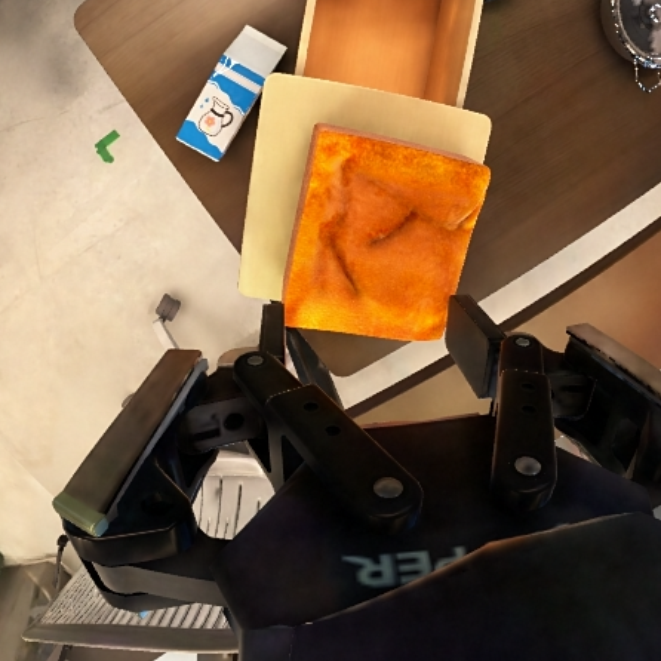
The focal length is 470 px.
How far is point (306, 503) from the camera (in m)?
0.08
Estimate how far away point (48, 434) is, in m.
1.42
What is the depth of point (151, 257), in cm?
117.3
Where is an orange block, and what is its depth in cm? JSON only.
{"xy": [400, 264], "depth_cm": 24.6}
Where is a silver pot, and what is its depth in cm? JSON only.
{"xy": [608, 9], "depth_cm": 31.9}
